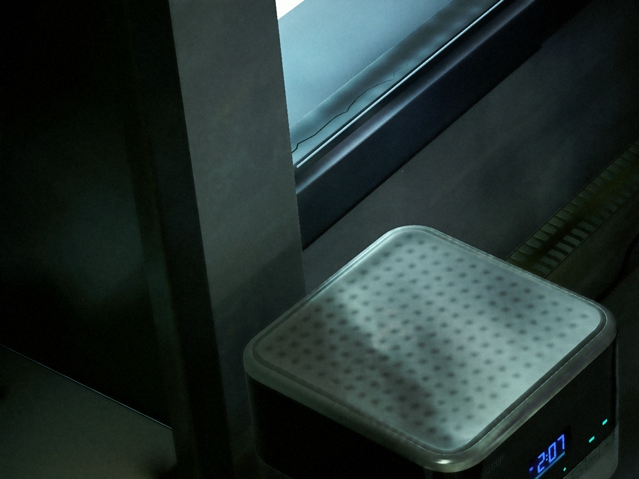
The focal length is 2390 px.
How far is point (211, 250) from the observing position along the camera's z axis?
1737 millimetres

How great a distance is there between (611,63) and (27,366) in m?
1.156

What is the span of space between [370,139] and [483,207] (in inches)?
9.46

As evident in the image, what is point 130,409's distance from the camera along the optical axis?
127.7cm

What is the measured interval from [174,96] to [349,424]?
56.9 centimetres

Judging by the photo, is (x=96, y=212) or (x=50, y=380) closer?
(x=96, y=212)

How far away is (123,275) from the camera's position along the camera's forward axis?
1.216 meters

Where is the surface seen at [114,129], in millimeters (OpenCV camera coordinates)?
(-99, -53, 1151)

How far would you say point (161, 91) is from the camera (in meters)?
1.089

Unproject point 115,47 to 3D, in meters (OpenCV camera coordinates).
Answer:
(-0.091, -0.086, 1.069)

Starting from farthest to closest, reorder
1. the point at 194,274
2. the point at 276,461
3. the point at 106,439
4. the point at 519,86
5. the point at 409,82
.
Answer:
the point at 519,86, the point at 409,82, the point at 276,461, the point at 106,439, the point at 194,274

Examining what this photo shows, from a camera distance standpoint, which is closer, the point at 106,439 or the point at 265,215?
the point at 106,439

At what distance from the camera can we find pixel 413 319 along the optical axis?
5.570 ft

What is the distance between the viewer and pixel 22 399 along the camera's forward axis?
129.1cm

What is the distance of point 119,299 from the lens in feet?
4.039

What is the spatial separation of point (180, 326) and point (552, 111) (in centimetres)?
117.0

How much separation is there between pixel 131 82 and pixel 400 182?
3.430ft

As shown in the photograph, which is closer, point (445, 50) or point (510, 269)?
point (510, 269)

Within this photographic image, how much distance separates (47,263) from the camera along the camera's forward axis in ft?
4.119

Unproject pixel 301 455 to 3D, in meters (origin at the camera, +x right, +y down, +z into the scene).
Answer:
(-0.013, 0.152, 1.689)

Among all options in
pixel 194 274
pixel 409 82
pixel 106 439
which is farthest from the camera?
pixel 409 82

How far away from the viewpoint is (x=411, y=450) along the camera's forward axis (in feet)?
5.234

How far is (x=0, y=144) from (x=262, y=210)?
0.563 m
